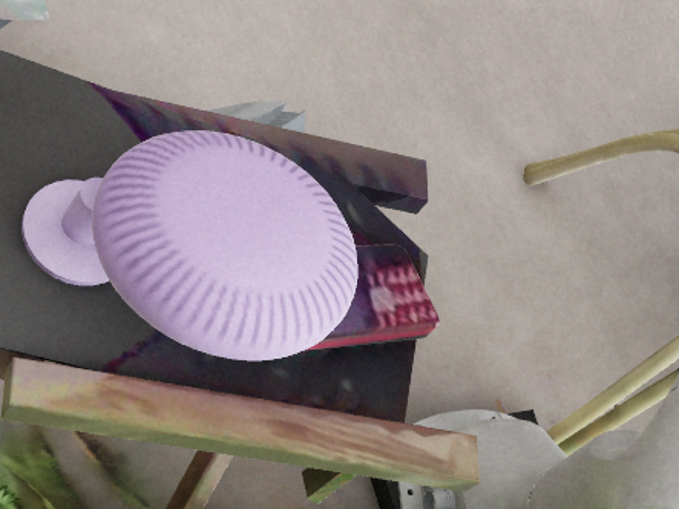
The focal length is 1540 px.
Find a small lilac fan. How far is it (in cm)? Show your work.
Pixel: (270, 244)
Opposite edges: (94, 178), (347, 309)
Size in pixels = √((347 − 94)² + (309 − 178)²) = 285 px
Actual size ≈ 16.6 cm
Depth = focal length × actual size / size in pixels = 1540 × 16.6 / 285 = 89.7 cm
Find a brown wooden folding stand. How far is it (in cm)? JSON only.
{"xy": [420, 462], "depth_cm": 96.1}
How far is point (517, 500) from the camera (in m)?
1.209
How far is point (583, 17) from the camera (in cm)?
169.7
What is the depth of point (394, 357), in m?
1.003
